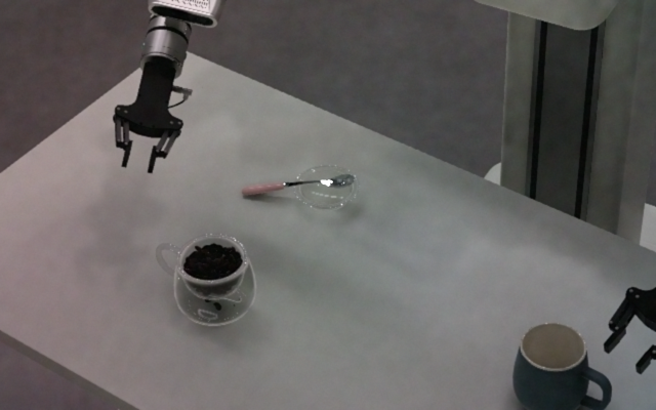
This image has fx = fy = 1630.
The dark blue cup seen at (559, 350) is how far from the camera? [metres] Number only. 1.98
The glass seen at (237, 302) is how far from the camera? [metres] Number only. 2.06
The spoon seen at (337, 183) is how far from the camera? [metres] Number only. 2.24
